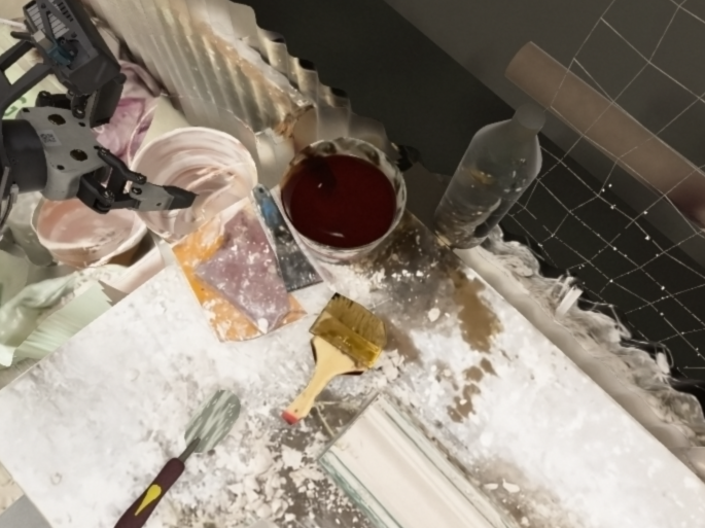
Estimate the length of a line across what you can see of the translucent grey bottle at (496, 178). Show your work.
True size: about 8.5 cm
Edge pixels: (465, 153), (519, 196)
Size in pixels = sqrt((519 - 465)^2 + (196 - 153)^2) = 69 px
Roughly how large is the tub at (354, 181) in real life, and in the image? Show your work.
True size: about 17.1 cm
Edge pixels: (299, 152), (384, 237)
Size in pixels = sqrt((384 - 299)^2 + (237 - 152)^2) = 120 px
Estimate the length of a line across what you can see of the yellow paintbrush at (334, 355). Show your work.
True size: about 18.7 cm
Edge pixels: (289, 424), (366, 308)
Size in pixels = sqrt((366 - 289)^2 + (424 - 308)^2) = 139 px
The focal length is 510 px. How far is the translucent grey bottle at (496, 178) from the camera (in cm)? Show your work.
Distance from the camera = focal length * true size / size in pixels = 510 * 8.5 / 69 = 62.8 cm
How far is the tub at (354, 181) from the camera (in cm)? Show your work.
Distance from the camera = focal length * true size / size in pixels = 510 * 17.1 / 120 = 72.7 cm
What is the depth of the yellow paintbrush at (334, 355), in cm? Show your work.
Distance from the camera = focal length * true size / size in pixels = 510 * 18.7 / 139 = 68.6 cm
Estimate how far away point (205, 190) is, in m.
1.250
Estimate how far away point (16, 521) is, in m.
1.019
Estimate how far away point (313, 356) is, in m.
0.702
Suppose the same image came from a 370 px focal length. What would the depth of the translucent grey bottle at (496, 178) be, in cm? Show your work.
Distance from the camera = focal length * true size / size in pixels = 370 * 8.5 / 69 = 45.6 cm
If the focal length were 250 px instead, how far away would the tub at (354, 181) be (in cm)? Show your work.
Distance from the camera = focal length * true size / size in pixels = 250 * 17.1 / 120 = 35.6 cm
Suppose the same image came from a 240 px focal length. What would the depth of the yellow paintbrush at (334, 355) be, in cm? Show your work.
Distance from the camera = focal length * true size / size in pixels = 240 * 18.7 / 139 = 32.3 cm
